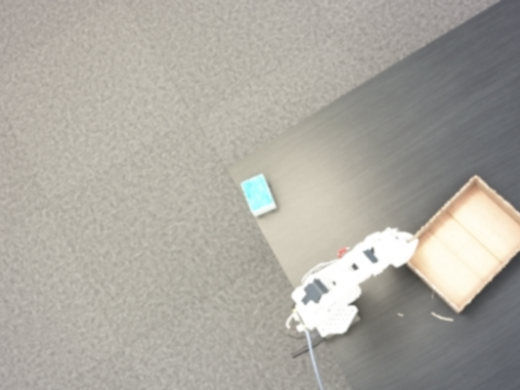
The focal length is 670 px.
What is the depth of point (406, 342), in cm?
134.9
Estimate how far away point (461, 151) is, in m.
1.434
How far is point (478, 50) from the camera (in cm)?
148.7
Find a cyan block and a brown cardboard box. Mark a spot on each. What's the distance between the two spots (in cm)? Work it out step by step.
Cyan block: pixel (256, 191), depth ≈ 142.6 cm
Brown cardboard box: pixel (443, 255), depth ≈ 137.6 cm
Gap across the image ≈ 41.1 cm
Depth gap = 142.6 − 137.6 = 5.0 cm
Straight-line distance = √(gap across the image² + depth gap²) = √(41.1² + 5.0²) = 41.4 cm
